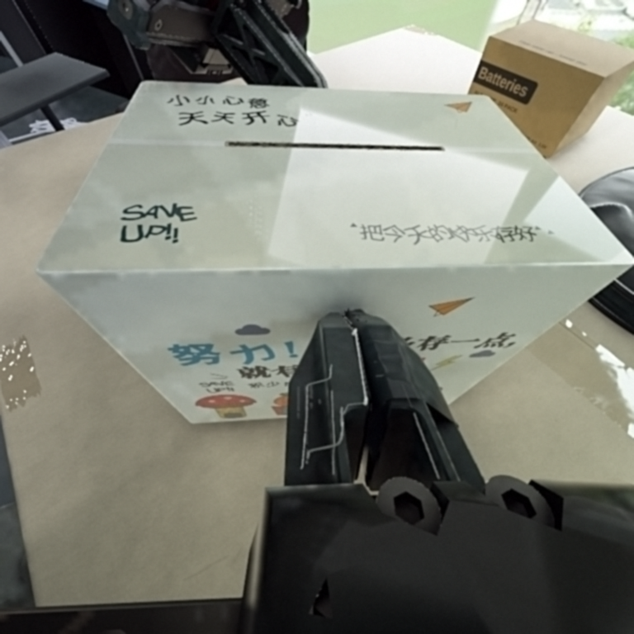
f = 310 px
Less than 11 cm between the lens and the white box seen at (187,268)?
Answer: Yes.
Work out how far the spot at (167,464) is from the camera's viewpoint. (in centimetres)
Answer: About 19.7 cm.
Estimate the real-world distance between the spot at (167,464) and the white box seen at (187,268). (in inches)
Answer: Best guess: 6.7 in.
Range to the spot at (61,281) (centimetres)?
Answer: The depth is 8.0 cm.
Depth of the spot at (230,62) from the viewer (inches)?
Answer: 6.3 in, roughly.
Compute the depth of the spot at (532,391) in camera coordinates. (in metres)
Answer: The camera is 0.223 m from the spot at (532,391).
